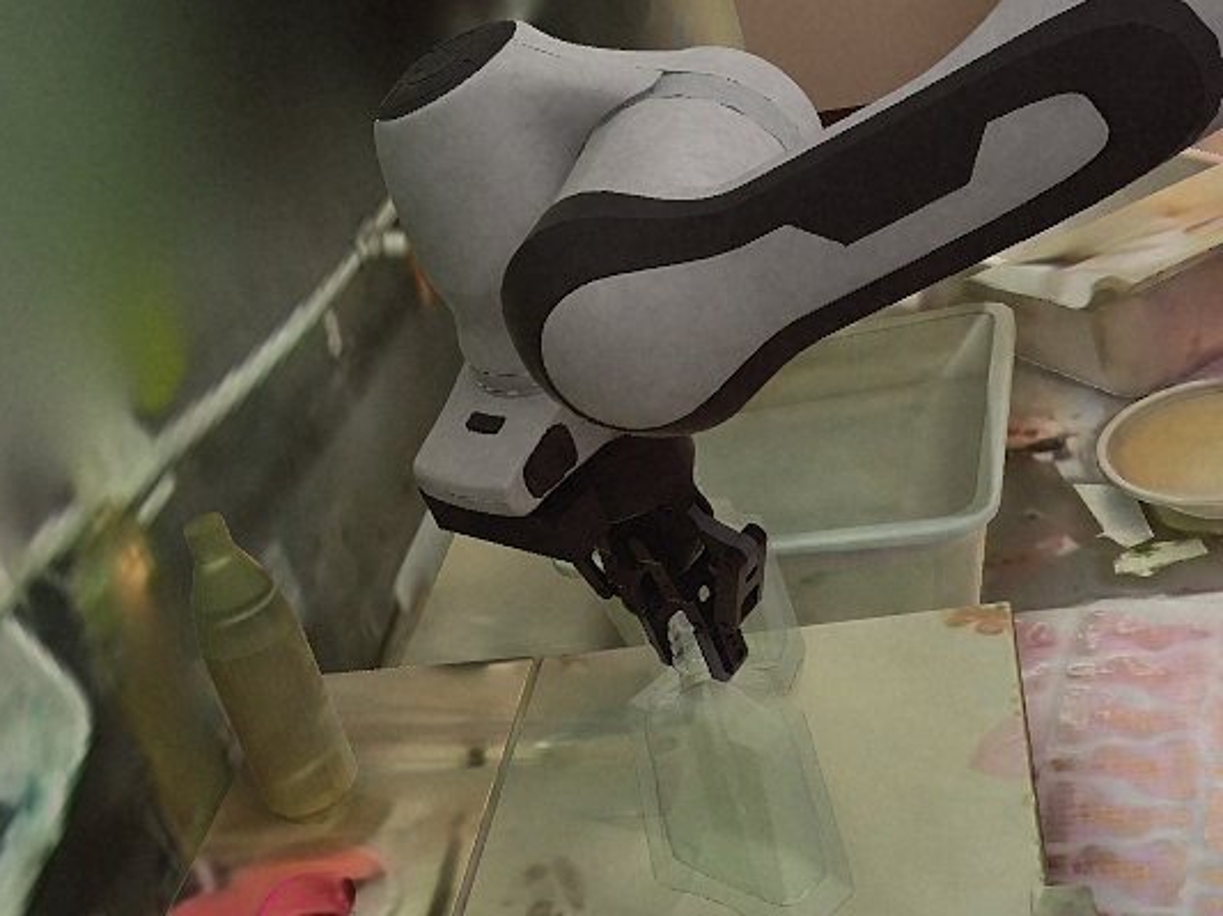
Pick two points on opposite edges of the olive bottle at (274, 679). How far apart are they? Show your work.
Physical span ≈ 7.0 cm
Edge pixels: (223, 702), (316, 662)
Apparent span = √((316 − 223)² + (702 − 662)²) = 101 px
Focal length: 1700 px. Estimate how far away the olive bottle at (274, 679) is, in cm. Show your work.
Distance = focal length × physical span ÷ apparent span = 1700 × 7.0 ÷ 101 = 117.8 cm
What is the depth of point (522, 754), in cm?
122.6
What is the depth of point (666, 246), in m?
0.581
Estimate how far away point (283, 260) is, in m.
1.562
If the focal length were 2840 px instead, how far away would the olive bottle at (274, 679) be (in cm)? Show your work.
Distance = focal length × physical span ÷ apparent span = 2840 × 7.0 ÷ 101 = 196.8 cm
